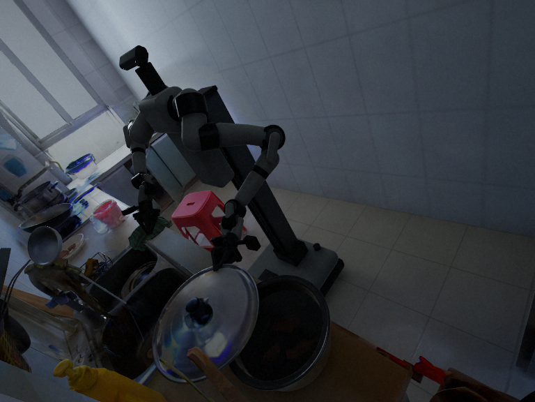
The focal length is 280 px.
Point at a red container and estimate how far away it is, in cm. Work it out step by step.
Location: (113, 220)
Endpoints: (96, 206), (117, 227)
Apparent size = √((117 - 96)² + (227 - 206)²) = 30 px
Physical size ≈ 18.0 cm
Distance from the camera = focal length × physical size / apparent size = 280 × 18.0 / 30 = 168.0 cm
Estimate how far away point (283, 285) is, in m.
0.713
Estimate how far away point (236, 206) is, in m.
0.941
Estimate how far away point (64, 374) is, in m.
0.505
